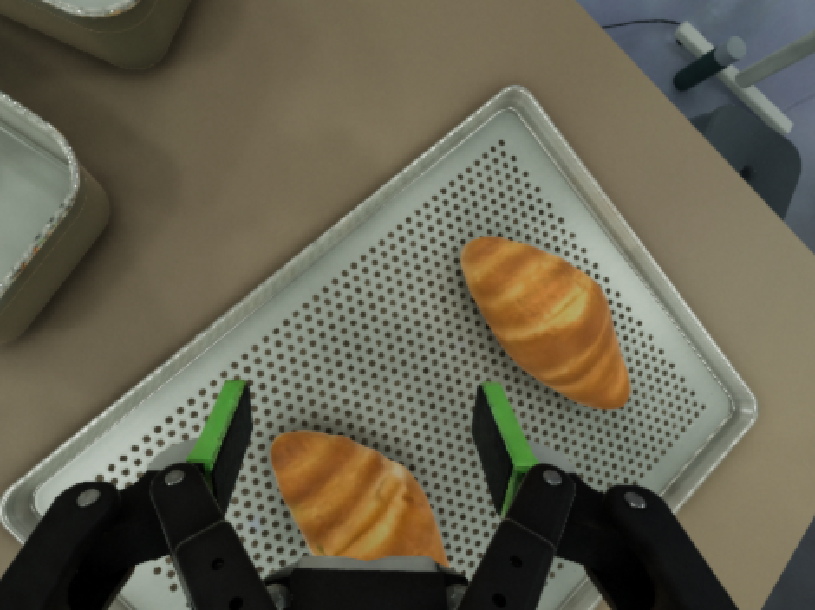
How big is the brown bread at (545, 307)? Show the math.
True size ≈ 13.2 cm
Endpoints: (503, 237), (606, 408)
Size in the image = √((606 − 503)² + (408 − 237)²) = 200 px
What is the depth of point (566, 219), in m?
0.295
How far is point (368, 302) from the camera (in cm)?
26.6
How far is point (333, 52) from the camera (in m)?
0.271
